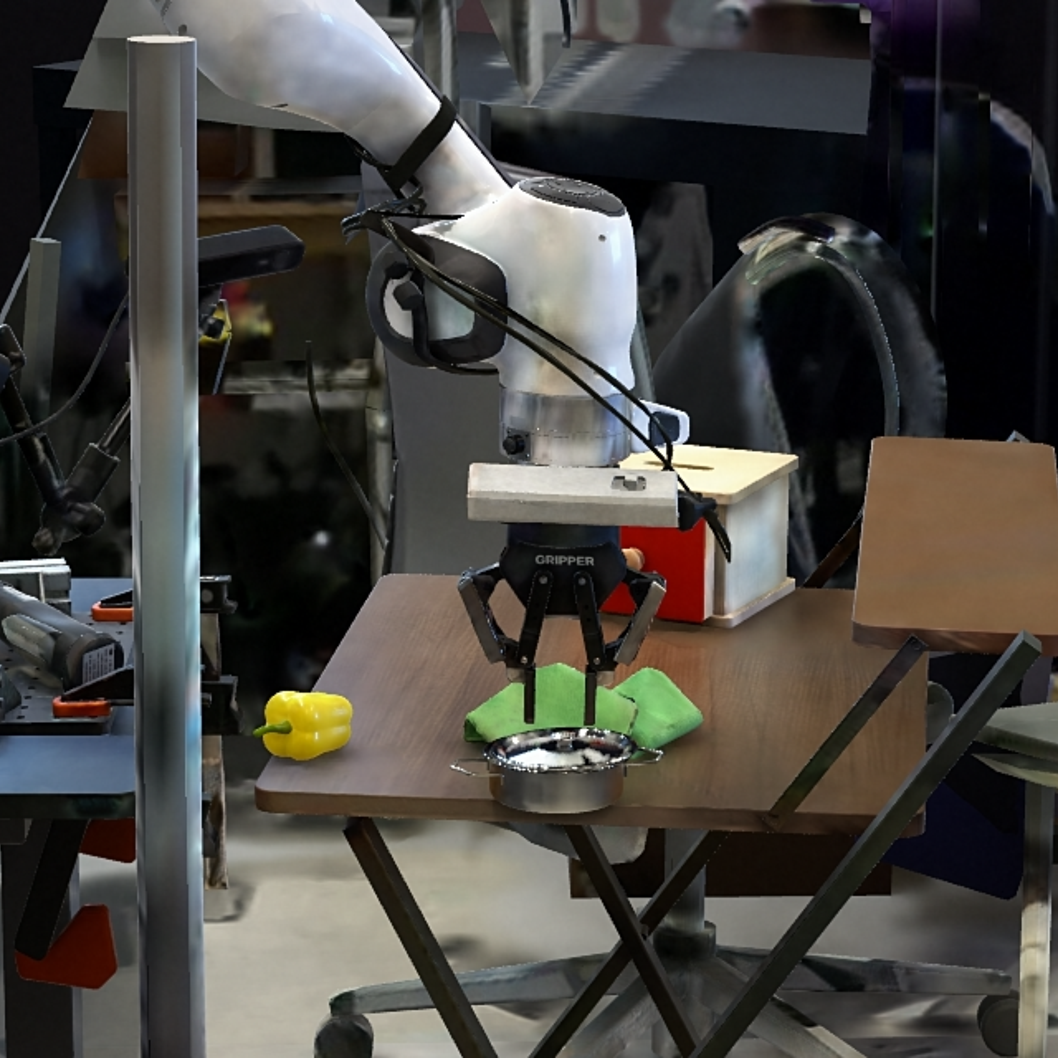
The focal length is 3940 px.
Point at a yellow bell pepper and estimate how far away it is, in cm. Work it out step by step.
Pixel: (323, 718)
Edge pixels: (300, 760), (304, 692)
Apparent size = sqrt((304 - 300)^2 + (760 - 692)^2) = 68 px
Real size ≈ 4.6 cm
Depth = focal length * real size / apparent size = 3940 * 4.6 / 68 = 266.5 cm
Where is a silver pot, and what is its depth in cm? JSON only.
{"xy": [546, 787], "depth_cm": 259.6}
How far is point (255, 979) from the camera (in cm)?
437.8
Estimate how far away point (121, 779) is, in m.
2.646
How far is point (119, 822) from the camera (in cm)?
305.7
